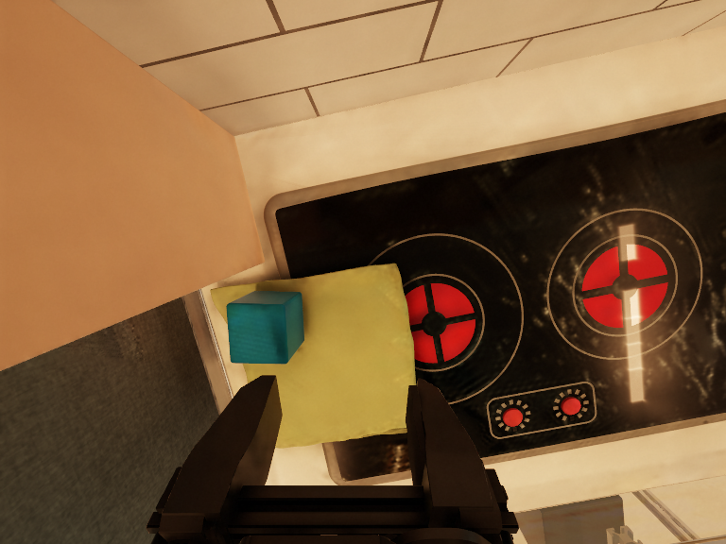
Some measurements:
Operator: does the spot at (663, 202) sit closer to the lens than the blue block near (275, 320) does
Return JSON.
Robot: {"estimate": false}
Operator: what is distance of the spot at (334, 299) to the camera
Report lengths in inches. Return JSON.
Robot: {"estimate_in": 6.8}
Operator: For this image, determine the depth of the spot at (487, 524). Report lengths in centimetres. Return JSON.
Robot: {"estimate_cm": 7.4}
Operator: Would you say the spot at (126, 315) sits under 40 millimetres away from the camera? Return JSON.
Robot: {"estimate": false}
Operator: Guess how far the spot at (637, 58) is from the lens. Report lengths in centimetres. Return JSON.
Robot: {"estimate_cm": 16.2}
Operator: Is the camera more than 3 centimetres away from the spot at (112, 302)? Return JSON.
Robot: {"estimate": true}
